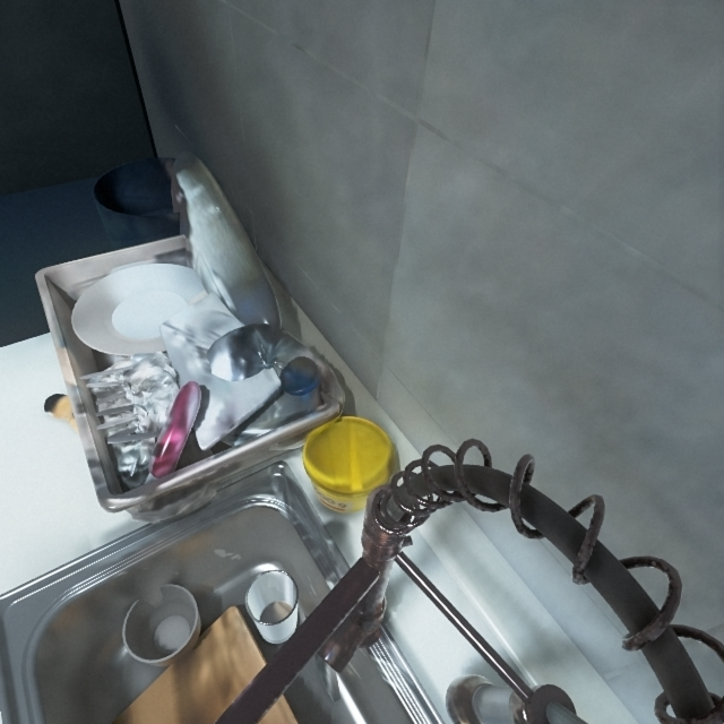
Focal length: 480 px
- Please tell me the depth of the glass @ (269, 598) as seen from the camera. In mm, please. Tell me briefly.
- I'd estimate 721 millimetres.
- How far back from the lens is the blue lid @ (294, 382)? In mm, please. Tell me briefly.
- About 666 millimetres from the camera.
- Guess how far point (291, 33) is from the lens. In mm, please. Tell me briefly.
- I'd estimate 528 millimetres.
